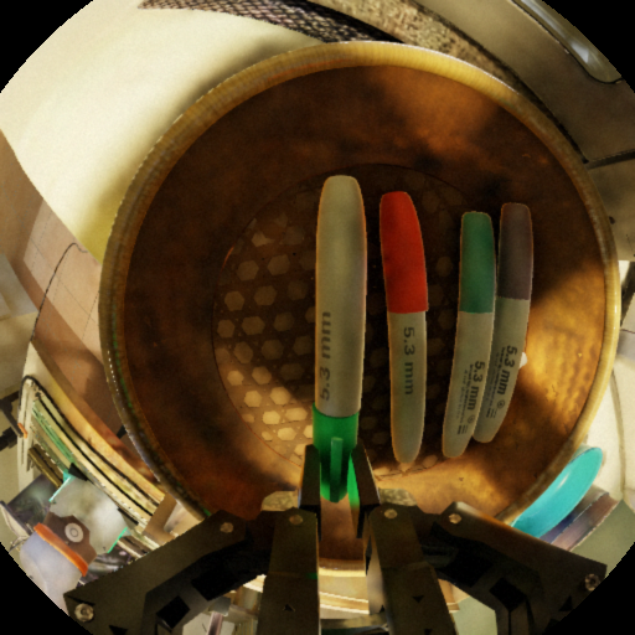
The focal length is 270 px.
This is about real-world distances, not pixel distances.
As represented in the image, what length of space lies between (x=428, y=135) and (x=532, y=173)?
0.06m

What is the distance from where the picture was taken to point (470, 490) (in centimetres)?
12.4

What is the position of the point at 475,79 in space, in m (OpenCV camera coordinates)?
(0.060, -0.091, 0.060)

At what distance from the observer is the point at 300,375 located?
13.1 cm

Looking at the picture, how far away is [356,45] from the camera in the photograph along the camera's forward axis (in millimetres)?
57

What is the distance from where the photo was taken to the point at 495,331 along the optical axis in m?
0.12

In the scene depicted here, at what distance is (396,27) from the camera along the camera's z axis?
0.244ft

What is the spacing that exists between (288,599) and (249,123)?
0.14 metres

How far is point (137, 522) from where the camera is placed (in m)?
0.32

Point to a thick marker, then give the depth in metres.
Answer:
[334, 416], 0.092 metres

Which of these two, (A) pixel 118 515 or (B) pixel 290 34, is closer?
(B) pixel 290 34

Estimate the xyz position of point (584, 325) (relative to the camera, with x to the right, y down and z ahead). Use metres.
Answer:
(0.151, 0.005, 0.097)

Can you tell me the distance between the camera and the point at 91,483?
303 mm

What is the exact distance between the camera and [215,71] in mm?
104

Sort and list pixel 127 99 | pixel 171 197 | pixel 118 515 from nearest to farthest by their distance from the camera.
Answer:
pixel 171 197, pixel 127 99, pixel 118 515

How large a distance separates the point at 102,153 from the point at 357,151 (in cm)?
16.4

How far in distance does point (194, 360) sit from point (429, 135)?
6.19 inches
